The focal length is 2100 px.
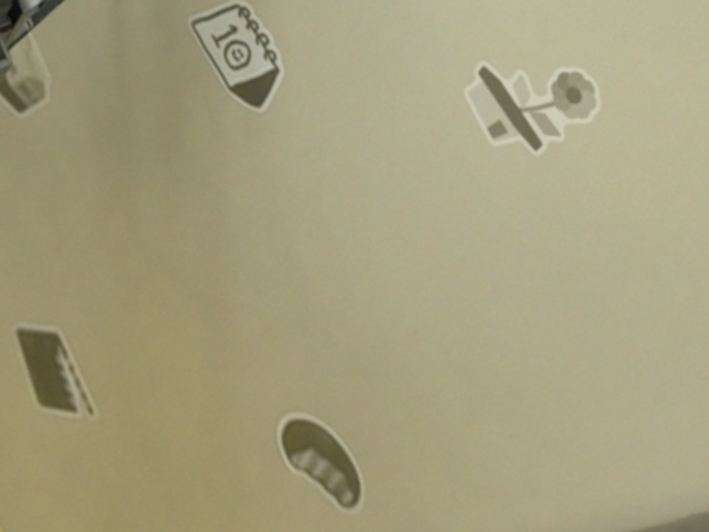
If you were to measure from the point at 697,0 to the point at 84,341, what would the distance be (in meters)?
0.42

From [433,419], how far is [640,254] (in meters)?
0.15

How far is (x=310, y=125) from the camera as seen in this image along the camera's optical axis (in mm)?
838

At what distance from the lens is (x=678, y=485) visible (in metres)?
0.79

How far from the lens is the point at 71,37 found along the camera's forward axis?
0.92 meters

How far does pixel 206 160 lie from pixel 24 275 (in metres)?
0.17

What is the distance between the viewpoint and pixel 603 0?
0.71 metres

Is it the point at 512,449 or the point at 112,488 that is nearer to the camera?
the point at 512,449

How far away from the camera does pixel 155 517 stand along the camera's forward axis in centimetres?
103.0

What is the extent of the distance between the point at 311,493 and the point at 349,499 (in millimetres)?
23

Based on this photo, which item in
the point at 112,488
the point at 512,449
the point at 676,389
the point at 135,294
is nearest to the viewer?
the point at 676,389

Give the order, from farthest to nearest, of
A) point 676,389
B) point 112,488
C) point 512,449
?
point 112,488 → point 512,449 → point 676,389

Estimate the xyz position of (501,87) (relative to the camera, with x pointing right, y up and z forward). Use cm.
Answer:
(5.3, 6.5, 76.1)

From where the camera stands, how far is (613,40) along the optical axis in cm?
71.7

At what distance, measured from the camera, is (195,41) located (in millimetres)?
864

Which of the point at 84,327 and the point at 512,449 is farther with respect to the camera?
the point at 84,327

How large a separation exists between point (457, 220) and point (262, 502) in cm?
22.0

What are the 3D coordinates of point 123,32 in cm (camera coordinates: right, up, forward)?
(-9.7, 9.9, 89.2)

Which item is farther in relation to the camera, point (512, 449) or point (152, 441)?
point (152, 441)

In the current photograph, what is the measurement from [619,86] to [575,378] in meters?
0.13

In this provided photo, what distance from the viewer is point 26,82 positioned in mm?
953

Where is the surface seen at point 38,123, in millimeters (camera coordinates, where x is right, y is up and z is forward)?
(-143, 65, 959)

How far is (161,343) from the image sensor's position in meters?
0.97
